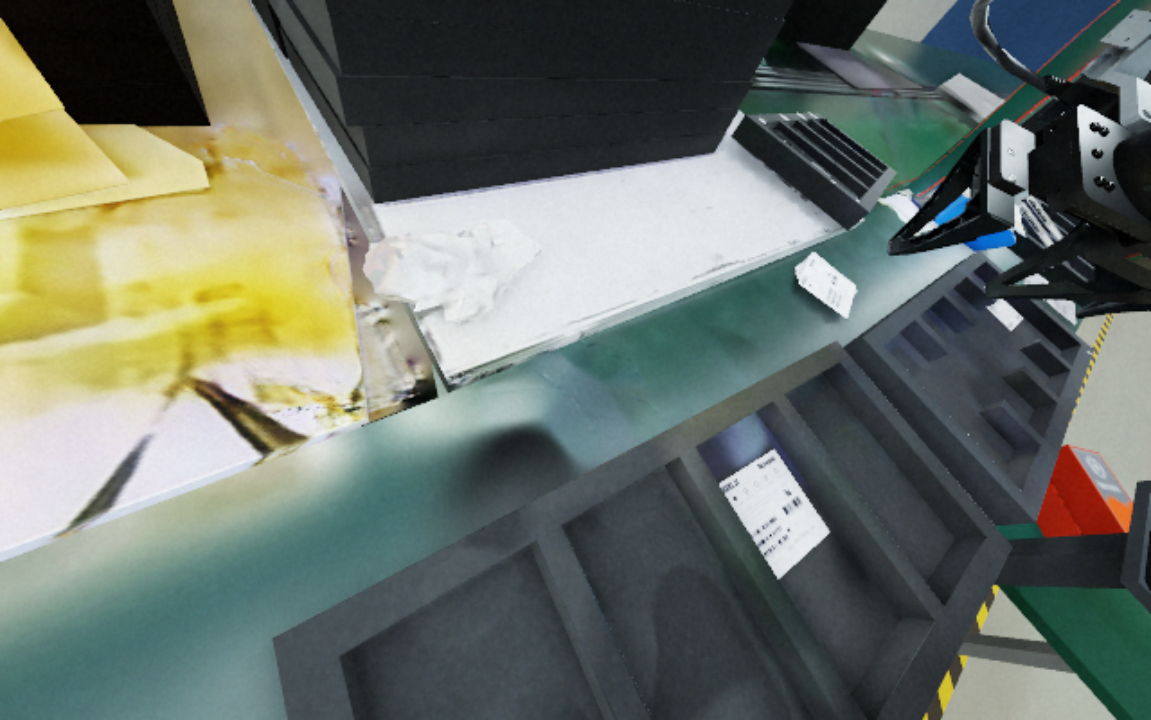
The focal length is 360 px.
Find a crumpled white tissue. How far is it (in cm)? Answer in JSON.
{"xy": [482, 272], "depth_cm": 28.2}
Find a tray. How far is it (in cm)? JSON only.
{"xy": [824, 191], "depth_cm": 50.4}
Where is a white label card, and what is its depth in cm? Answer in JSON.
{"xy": [831, 288], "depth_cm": 46.4}
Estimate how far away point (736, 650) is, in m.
0.229
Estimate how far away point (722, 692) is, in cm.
21.6
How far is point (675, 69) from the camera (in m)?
0.383
